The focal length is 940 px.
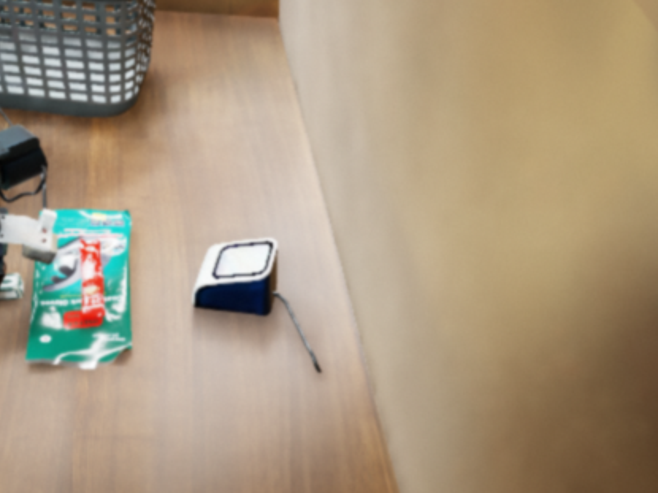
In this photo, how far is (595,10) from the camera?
0.608 m

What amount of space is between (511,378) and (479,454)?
120 millimetres

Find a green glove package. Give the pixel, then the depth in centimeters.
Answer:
(61, 286), 134.2 centimeters

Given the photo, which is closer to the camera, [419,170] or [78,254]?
[419,170]

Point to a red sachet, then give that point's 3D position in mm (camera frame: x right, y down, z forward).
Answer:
[91,290], at (-336, 63, 1325)

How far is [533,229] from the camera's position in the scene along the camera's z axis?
71.9 centimetres

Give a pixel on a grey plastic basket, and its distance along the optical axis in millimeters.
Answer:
(24, 76), 1599 millimeters

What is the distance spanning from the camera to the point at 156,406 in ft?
3.985

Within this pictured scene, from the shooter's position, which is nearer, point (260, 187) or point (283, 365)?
point (283, 365)

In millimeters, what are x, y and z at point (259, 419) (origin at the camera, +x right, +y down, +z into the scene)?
(-91, 226, 1216)

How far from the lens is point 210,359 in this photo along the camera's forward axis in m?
1.285

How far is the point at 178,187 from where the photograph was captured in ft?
5.107

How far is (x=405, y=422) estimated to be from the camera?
1.126 metres

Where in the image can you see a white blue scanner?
(240, 268)

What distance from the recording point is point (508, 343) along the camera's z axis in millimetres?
780

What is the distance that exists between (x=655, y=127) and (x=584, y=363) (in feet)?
0.590

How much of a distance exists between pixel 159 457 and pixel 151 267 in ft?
1.139

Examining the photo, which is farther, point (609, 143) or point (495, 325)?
point (495, 325)

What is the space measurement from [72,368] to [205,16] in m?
0.985

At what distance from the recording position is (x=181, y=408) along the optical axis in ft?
3.992

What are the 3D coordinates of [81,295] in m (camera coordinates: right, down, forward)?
(-0.351, 0.070, 1.332)
